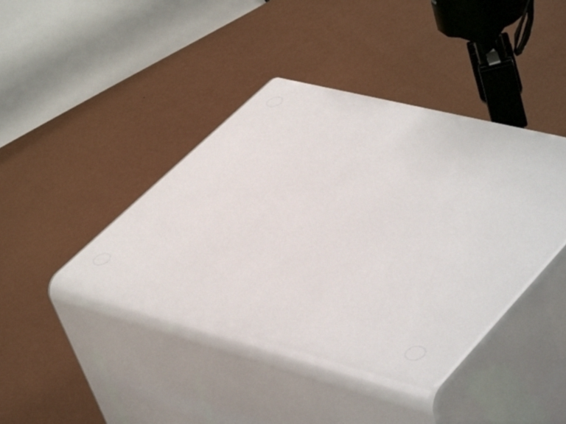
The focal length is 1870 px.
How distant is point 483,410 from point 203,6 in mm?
1187

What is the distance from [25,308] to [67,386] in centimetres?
15.0

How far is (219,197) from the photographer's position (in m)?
1.388

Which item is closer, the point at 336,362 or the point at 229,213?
the point at 336,362

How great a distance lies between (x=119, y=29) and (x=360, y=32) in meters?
0.354

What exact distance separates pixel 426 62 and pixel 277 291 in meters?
0.791

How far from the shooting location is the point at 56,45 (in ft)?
7.653

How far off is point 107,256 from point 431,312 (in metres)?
0.275

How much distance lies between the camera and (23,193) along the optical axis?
2.043m

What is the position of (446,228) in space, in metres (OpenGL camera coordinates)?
(0.112, -0.011, -1.278)

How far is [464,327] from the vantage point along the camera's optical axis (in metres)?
1.188

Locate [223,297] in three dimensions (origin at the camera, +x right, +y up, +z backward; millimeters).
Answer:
(-41, -59, -1286)

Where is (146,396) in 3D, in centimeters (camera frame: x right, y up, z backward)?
(-10.0, -13.5, -137.0)

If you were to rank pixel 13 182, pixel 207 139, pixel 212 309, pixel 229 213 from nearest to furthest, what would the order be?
pixel 212 309 → pixel 229 213 → pixel 207 139 → pixel 13 182

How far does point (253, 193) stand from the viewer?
1380 millimetres

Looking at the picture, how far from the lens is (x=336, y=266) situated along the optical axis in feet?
4.194

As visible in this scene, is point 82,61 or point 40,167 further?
point 82,61

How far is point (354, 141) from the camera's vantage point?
1398 mm

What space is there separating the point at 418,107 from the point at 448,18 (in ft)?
0.391

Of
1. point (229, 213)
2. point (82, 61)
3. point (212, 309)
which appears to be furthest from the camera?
point (82, 61)

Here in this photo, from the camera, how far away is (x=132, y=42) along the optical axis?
2277 millimetres

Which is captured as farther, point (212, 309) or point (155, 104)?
point (155, 104)

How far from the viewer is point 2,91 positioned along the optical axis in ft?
7.477
